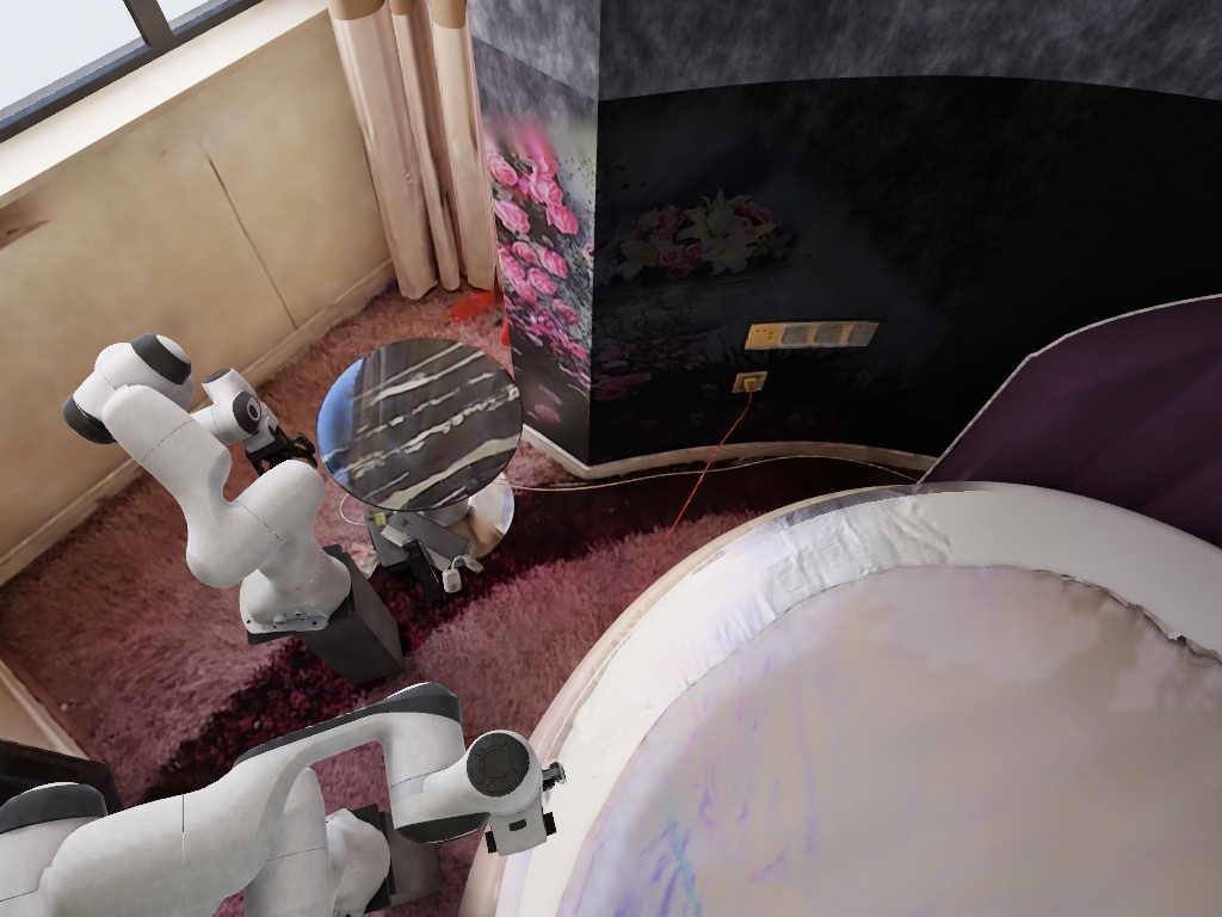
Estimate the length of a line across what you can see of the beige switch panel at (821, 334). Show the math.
Actual size ≈ 32.3 cm
Endpoints: (747, 336), (874, 333)
Size in pixels = √((874 - 747)² + (336 - 333)²) = 127 px
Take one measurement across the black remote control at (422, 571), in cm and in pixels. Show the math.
Actual size ≈ 18.7 cm
Endpoints: (408, 541), (437, 600)
Size in pixels = √((437 - 408)² + (600 - 541)²) = 66 px
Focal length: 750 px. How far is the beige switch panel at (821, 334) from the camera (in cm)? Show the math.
Depth = focal length × actual size / size in pixels = 750 × 32.3 / 127 = 190.7 cm
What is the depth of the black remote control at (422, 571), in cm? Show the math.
Depth = focal length × actual size / size in pixels = 750 × 18.7 / 66 = 212.5 cm
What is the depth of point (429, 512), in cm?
212.6
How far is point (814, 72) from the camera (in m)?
1.25
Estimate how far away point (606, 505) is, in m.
2.30
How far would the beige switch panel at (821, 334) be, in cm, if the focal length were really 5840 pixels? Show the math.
Depth = focal length × actual size / size in pixels = 5840 × 32.3 / 127 = 1485.3 cm
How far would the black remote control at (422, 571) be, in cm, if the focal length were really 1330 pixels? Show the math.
Depth = focal length × actual size / size in pixels = 1330 × 18.7 / 66 = 376.8 cm
